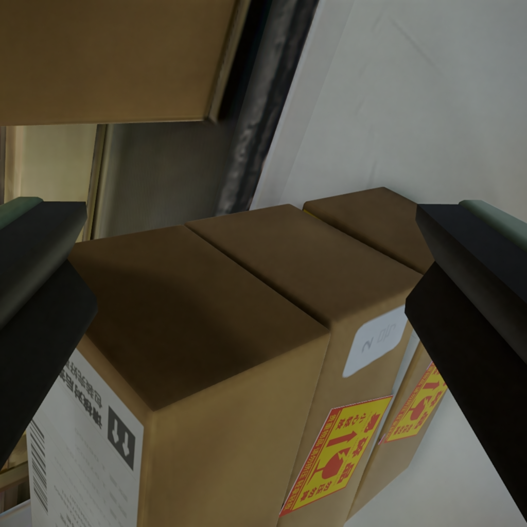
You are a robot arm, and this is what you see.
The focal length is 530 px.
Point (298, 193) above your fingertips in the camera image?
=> yes
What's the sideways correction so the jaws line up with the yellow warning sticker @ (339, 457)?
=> right by 3.4 cm
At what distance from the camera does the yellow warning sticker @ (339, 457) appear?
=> 21.6 cm
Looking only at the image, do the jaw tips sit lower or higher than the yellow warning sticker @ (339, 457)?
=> higher
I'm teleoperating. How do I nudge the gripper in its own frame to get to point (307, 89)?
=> right by 3.1 cm, up by 1.6 cm, forward by 23.0 cm
